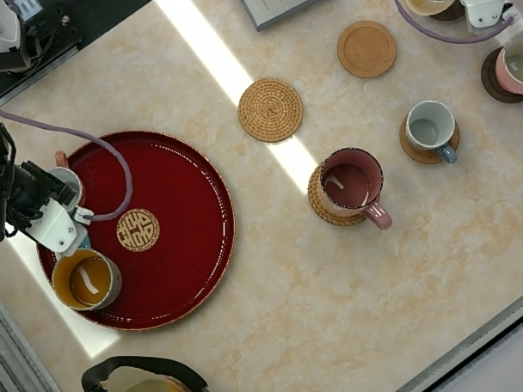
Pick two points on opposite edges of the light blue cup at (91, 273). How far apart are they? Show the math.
Physical size: about 9.0 cm
Endpoints: (61, 302), (109, 258)
Size in the image = sqrt((109 - 61)^2 + (302 - 258)^2) = 65 px
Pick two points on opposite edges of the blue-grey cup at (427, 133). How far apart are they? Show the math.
Physical size: about 6.9 cm
Endpoints: (406, 135), (454, 131)
Size in the image = sqrt((454 - 406)^2 + (135 - 131)^2) = 48 px
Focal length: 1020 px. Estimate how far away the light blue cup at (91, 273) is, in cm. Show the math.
Distance from the camera = focal length * physical size / size in the image = 1020 * 9.0 / 65 = 141.2 cm
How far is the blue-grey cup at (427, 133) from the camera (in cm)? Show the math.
Distance from the camera = focal length * physical size / size in the image = 1020 * 6.9 / 48 = 146.6 cm
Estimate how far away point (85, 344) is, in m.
1.525
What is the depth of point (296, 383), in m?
1.507
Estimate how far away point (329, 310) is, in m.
1.525
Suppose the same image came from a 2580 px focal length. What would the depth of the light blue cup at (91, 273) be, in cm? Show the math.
Distance from the camera = focal length * physical size / size in the image = 2580 * 9.0 / 65 = 357.2 cm
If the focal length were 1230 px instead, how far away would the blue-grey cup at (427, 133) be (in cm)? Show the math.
Distance from the camera = focal length * physical size / size in the image = 1230 * 6.9 / 48 = 176.8 cm
